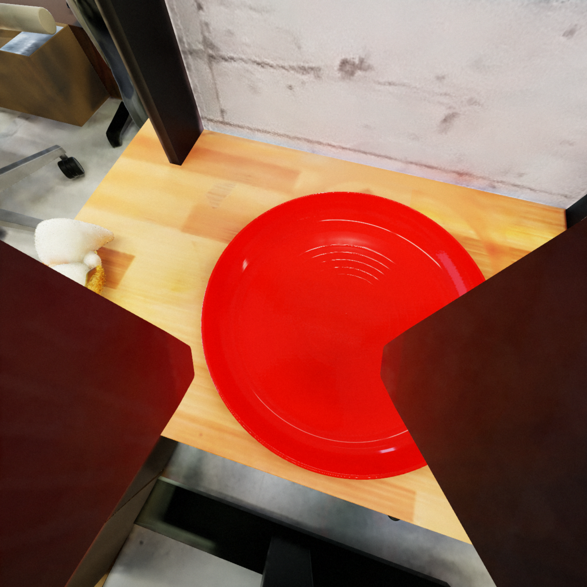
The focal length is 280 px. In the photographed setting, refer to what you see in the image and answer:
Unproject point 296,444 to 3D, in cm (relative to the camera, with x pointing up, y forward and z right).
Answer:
(-8.4, 15.4, 0.1)

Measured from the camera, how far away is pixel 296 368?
17.5cm

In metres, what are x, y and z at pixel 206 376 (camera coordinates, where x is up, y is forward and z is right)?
(-0.053, 0.178, -0.056)

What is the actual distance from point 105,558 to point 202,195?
0.673 metres

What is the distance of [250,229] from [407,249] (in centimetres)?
11.9

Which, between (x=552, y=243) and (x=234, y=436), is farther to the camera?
(x=234, y=436)

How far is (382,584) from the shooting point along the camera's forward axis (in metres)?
0.540

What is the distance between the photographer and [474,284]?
185 mm

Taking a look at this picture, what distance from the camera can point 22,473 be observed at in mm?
36

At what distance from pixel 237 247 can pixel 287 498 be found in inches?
25.90

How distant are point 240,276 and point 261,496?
64.1 centimetres

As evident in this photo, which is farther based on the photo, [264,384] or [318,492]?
[318,492]

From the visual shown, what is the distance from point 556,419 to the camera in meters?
0.033

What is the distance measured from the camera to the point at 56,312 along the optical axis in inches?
1.59

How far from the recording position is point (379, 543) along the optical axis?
0.594 m

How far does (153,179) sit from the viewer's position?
241mm

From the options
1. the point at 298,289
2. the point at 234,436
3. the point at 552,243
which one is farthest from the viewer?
the point at 298,289
